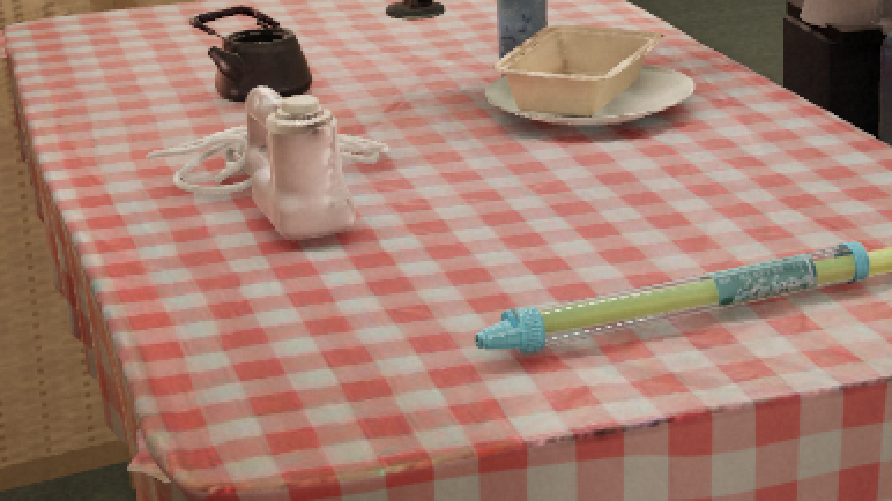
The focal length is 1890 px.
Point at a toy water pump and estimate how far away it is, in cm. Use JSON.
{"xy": [826, 264], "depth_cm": 136.1}
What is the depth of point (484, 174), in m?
1.68
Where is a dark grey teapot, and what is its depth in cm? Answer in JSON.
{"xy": [246, 65], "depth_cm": 192.5}
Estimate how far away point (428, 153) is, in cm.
174.8
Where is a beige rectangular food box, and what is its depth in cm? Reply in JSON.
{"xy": [558, 54], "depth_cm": 192.8}
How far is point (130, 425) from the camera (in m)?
1.31
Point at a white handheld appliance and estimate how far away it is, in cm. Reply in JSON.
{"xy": [283, 146], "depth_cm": 150.7}
